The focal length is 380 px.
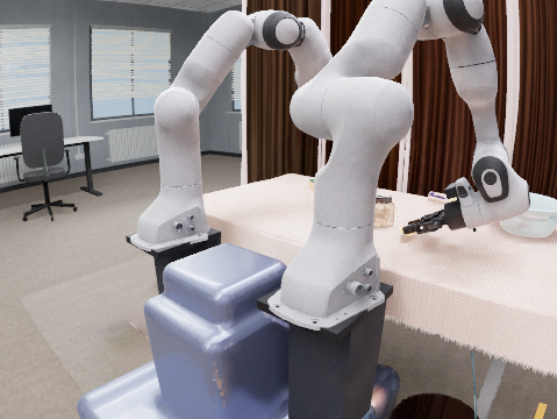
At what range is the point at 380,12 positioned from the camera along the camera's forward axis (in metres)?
0.59

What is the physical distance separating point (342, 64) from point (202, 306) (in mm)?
507

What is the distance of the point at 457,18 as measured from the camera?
0.60 metres

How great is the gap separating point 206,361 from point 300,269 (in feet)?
0.80

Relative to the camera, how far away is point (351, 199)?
2.009 ft

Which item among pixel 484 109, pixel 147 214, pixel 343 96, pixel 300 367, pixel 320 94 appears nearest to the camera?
pixel 343 96

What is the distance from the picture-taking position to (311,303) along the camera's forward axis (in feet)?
1.97

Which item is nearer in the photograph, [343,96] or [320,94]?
[343,96]

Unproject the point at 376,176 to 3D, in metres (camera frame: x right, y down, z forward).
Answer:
(0.161, -0.055, 0.615)

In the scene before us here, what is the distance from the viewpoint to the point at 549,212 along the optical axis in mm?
907

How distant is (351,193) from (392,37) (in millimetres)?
275

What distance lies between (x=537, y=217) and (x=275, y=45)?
87.1cm

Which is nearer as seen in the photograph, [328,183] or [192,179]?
[328,183]

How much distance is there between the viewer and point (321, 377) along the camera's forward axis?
0.71m

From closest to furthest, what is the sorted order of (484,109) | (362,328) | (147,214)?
(362,328) → (484,109) → (147,214)

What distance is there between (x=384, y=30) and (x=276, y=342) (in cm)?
64.1

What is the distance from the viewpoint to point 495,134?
0.84 meters

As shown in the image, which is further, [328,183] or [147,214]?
[147,214]

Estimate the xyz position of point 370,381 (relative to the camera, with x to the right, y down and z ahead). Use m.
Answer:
(0.202, 0.381, 0.771)

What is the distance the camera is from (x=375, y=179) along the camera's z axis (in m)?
0.62

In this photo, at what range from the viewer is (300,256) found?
25.74 inches

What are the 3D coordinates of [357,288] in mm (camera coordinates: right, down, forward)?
(132, 131, 620)

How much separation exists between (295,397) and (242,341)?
0.21 m
